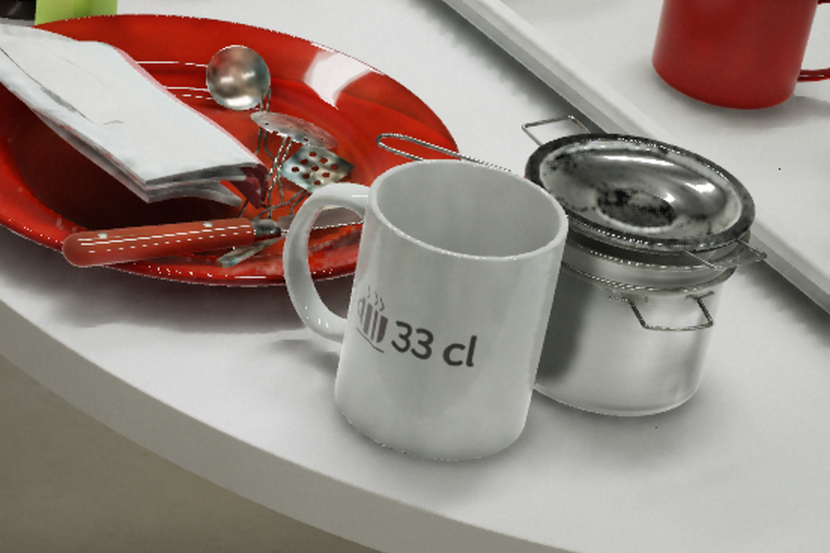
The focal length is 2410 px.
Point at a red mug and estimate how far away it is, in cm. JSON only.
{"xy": [755, 2], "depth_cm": 125.6}
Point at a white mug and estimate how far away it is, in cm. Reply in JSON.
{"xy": [426, 370], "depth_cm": 96.3}
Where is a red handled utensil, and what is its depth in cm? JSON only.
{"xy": [226, 236], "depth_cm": 105.4}
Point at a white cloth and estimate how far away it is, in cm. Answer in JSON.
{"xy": [142, 131], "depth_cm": 110.0}
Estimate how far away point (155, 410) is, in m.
1.00
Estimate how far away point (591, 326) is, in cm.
100.9
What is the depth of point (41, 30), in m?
1.19
